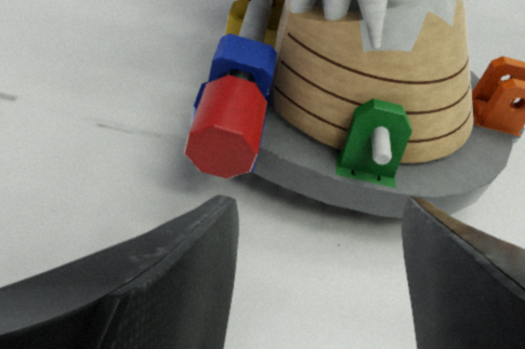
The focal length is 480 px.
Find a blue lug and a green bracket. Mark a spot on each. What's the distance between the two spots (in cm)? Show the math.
Blue lug: at (251, 63), depth ~ 18.8 cm
Green bracket: at (373, 134), depth ~ 19.0 cm
Offset across the image ~ 5.5 cm
Depth offset = 19.0 - 18.8 = 0.2 cm
Distance = sqrt(offset across the image**2 + depth offset**2) = sqrt(5.5**2 + 0.2**2) = 5.5 cm
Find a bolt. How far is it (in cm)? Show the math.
Position in the image: (238, 124)
Opposite edges: (196, 114), (261, 132)
Apparent size = sqrt((261 - 196)**2 + (132 - 114)**2) = 67 px
Actual size ~ 2.4 cm
Distance = focal length * actual size / apparent size = 480 * 2.4 / 67 = 17.2 cm
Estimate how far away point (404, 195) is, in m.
0.198
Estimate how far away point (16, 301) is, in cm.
4.8
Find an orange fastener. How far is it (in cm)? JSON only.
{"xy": [501, 117], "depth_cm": 24.2}
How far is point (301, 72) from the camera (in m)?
0.196
